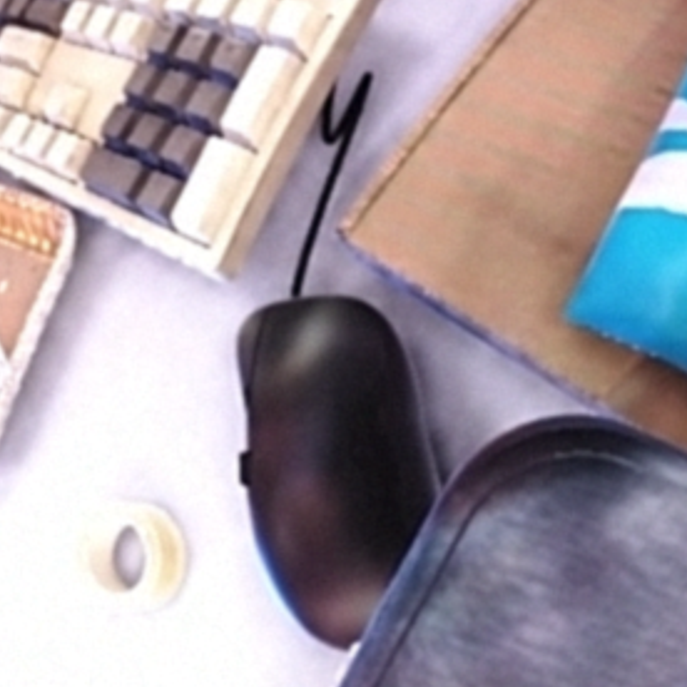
- Does the point at (x=419, y=436) appear deeper in the image than the point at (x=48, y=105)?
Options: Yes | No
- No
- Quick check: how far is the point at (x=48, y=105) from the point at (x=461, y=419)?
Options: 35.2cm | 22.1cm
- 22.1cm
- What's the as-the-crow-flies distance from the point at (x=128, y=65) to the point at (x=484, y=421)?
Options: 11.7cm | 20.8cm
- 20.8cm
- The point at (x=541, y=232) — depth?
Options: 22.8cm | 42.0cm
- 22.8cm
- Does the point at (x=128, y=65) lie farther from the camera than the point at (x=484, y=421)?
Options: No | Yes
- Yes
- Compute the depth of the point at (x=461, y=419) in camera coordinates.
Options: 44.1cm | 137.2cm | 77.8cm | 25.0cm
- 25.0cm
- What distance is the point at (x=461, y=516) from the camera at?
Options: 12.5cm | 5.8cm
- 12.5cm
